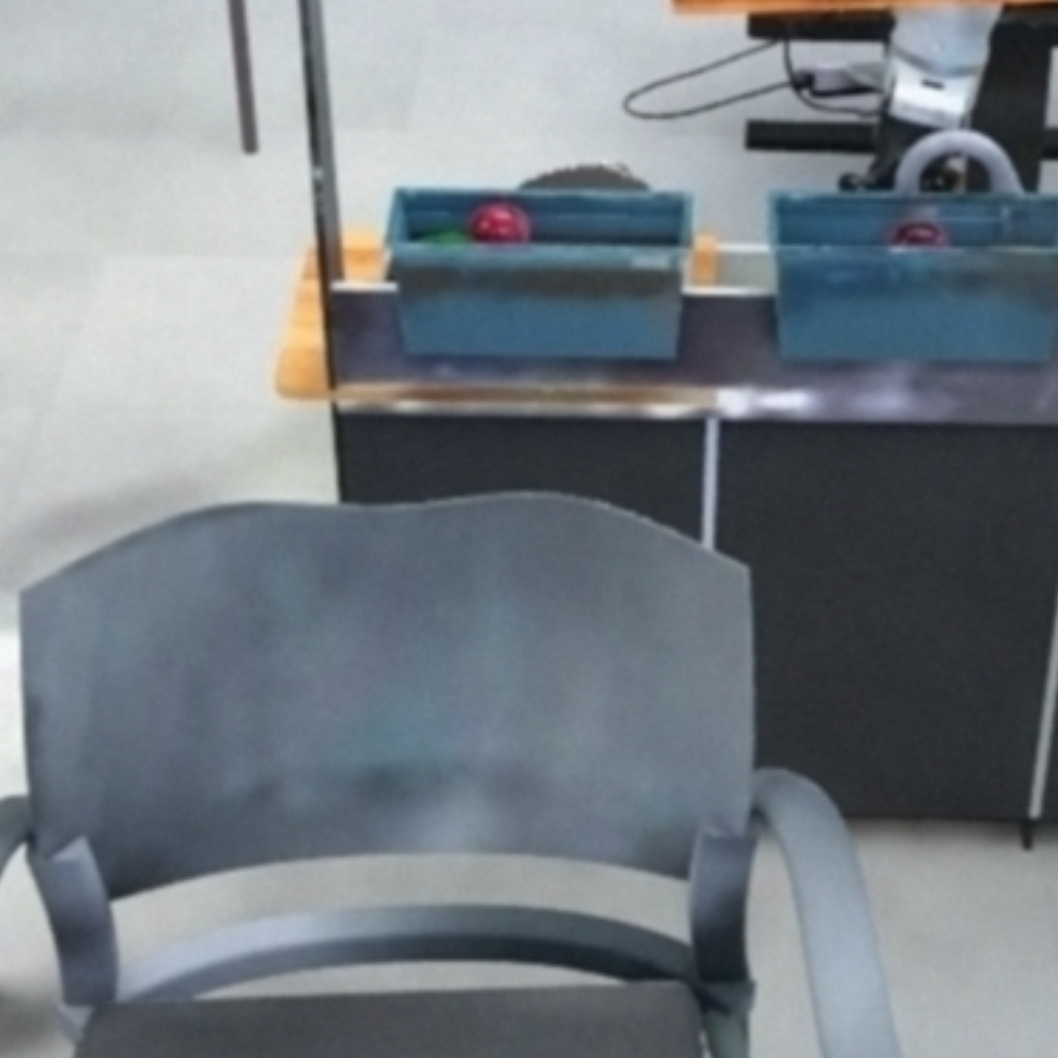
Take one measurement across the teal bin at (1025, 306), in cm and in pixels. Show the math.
Actual span ≈ 14.3 cm
Edges: (923, 359), (925, 192)
Apparent span = √((925 - 923)² + (359 - 192)²) = 167 px
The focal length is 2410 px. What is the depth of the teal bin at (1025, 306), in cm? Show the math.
Depth = focal length × actual span / apparent span = 2410 × 14.3 / 167 = 206.4 cm
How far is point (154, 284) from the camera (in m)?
3.420
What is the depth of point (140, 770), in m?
1.660
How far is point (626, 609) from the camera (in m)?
1.666
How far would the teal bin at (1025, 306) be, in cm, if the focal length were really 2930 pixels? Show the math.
Depth = focal length × actual span / apparent span = 2930 × 14.3 / 167 = 250.9 cm
